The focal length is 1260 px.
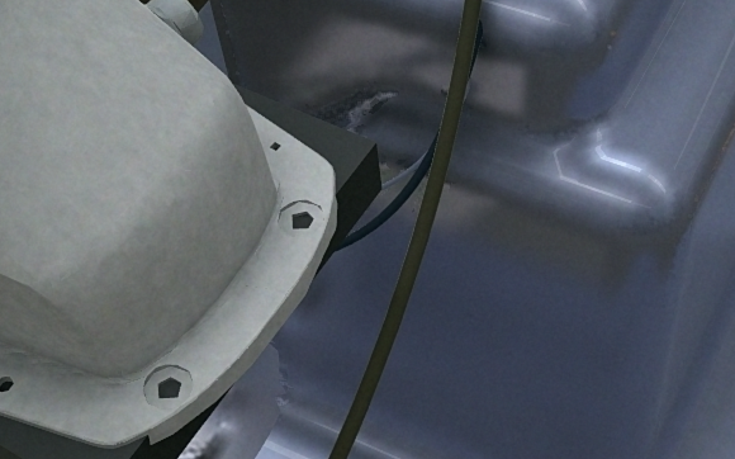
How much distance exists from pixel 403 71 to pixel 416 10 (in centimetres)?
3.9

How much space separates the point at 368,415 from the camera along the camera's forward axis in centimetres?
81.4

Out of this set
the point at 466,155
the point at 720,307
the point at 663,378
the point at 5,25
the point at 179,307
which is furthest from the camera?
the point at 720,307

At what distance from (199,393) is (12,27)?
13.1cm

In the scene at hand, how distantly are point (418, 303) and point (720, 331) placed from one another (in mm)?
254

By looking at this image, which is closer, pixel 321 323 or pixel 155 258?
pixel 155 258

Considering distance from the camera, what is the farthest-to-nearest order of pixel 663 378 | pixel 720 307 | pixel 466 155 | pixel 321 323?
pixel 720 307 > pixel 321 323 > pixel 663 378 > pixel 466 155

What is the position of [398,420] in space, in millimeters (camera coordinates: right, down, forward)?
(20, 122, 803)

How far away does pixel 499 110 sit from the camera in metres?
0.56

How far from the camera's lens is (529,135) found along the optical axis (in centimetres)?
56.1

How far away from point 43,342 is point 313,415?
1.417 ft

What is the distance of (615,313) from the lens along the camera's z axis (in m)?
0.60

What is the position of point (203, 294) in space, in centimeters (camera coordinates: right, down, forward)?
(-5.5, 2.2, 42.4)

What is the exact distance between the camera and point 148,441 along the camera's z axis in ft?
1.35

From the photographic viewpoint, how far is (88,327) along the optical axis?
39.5cm

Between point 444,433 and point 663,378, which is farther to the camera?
point 444,433

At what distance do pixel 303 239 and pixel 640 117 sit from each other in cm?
19.5

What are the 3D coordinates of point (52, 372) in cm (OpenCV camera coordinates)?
(-10.7, 4.8, 42.3)

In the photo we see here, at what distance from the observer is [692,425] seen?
0.80 m

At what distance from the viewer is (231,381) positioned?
42.3 cm

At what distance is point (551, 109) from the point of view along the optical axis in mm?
549

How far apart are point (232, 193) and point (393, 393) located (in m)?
0.39

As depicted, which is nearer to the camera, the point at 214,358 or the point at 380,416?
the point at 214,358
